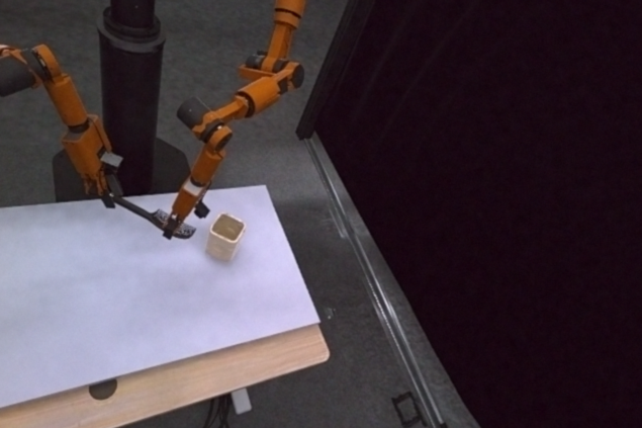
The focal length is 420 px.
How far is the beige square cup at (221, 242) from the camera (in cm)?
116.7
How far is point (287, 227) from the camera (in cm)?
217.4
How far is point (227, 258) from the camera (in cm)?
116.8
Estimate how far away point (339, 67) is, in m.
2.254
